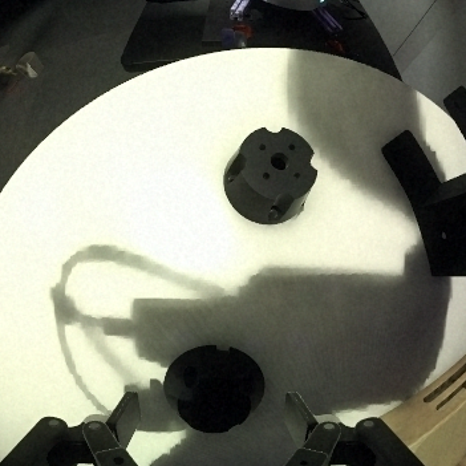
What is the projected distance from the fingertips to the spot at pixel [65, 398] along the approach direction in cm?
2.4cm.

can u tell if the spot at pixel [65, 398] is left or right of gripper
Left.

Is the spot at pixel [117, 327] leftwards compared to the claw?
Yep.

Determine the left-right offset of the spot at pixel [223, 227] from the fingertips. I need it in cm.
Right by 0.8cm.

Along the direction of approach, how far does the spot at pixel [223, 227] lie ahead of the tips in cm?
2.3cm.

Looking at the wrist camera feed, what's the up/down separation between the spot at pixel [117, 327] and the gripper's pointing line in cm?
Up by 3.9cm.

